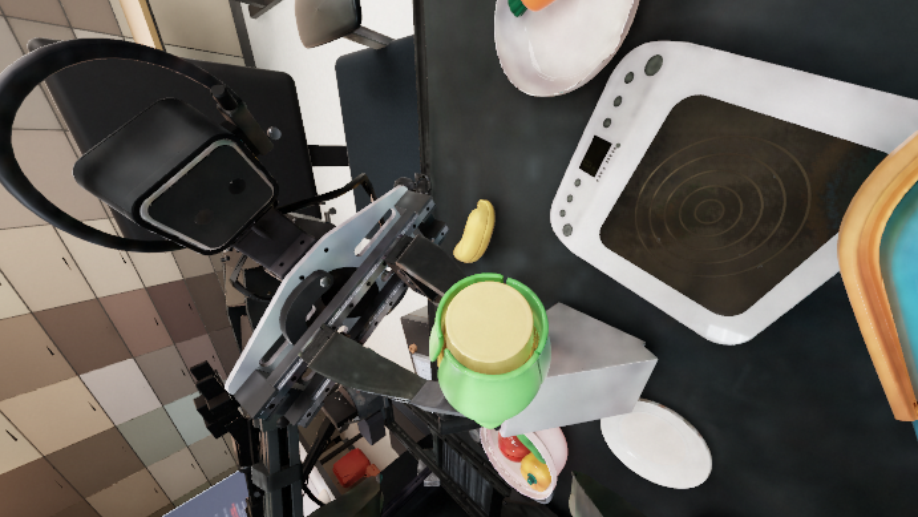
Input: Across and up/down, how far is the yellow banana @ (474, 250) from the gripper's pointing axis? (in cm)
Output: To line the gripper up with the yellow banana @ (474, 250) in its own frame, it should move 0.4 cm to the left and 3.5 cm up.
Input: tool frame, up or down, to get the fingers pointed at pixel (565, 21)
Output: In gripper coordinates, the vertical direction toward pixel (565, 21) is up.
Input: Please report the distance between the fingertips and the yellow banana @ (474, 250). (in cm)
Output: That's about 28.8 cm.
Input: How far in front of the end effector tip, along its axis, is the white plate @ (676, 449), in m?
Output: It's 0.174 m.
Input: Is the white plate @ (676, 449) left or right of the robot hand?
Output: That's right.
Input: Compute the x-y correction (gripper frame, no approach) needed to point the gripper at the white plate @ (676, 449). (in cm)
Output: Shift 19.6 cm to the right and 14.9 cm down.
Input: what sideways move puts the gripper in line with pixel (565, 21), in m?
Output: 0.072 m to the right or so.
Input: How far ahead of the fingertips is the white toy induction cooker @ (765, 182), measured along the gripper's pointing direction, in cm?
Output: Roughly 11.1 cm ahead of the tips.
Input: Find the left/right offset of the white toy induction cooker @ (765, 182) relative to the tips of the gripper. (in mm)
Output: Something like 169 mm to the right.
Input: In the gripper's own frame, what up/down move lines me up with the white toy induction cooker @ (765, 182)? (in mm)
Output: Shift 96 mm up.
